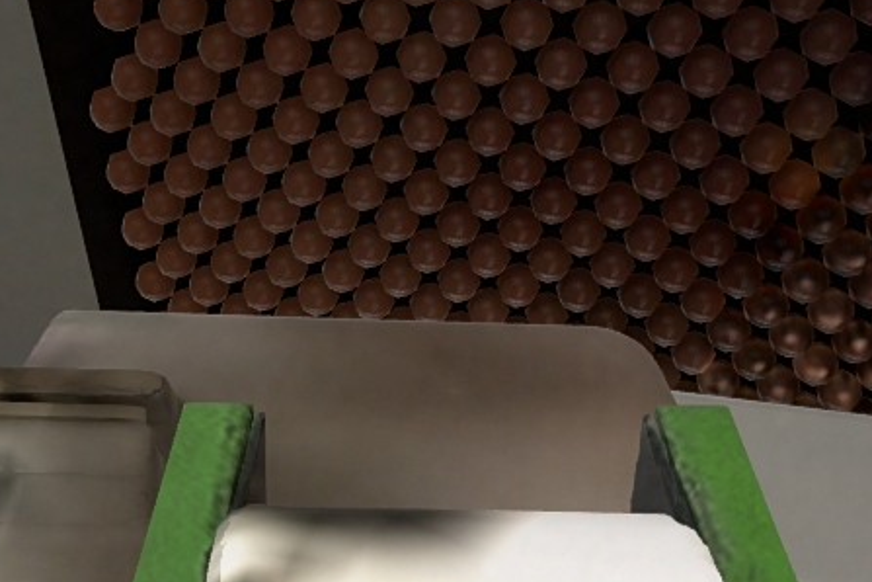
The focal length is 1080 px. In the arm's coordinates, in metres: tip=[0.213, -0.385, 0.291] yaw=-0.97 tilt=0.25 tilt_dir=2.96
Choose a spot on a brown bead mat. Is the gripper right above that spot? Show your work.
Brown bead mat: at (398, 161)
Spot straight below the gripper: above the picture
Offset right in the picture ≈ -0.060 m
Offset up in the picture ≈ -0.137 m
Picture right, in the arm's axes = (cos(yaw), sin(yaw)) = (cos(-0.97), sin(-0.97)) = (0.565, -0.825)
Picture up, in the arm's axes = (-sin(yaw), cos(yaw)) = (0.825, 0.565)
Move = offset right × picture right + offset up × picture up = -0.060 × (0.565, -0.825) + (-0.137) × (0.825, 0.565) = (-0.147, -0.028) m
New position = tip + move = (0.213, -0.385) + (-0.147, -0.028) = (0.066, -0.413) m
Length of the move = √((-0.147)² + (-0.028)²) = 0.150 m
Lined up (within 0.02 m)? 0.150 ≥ 0.02, so no
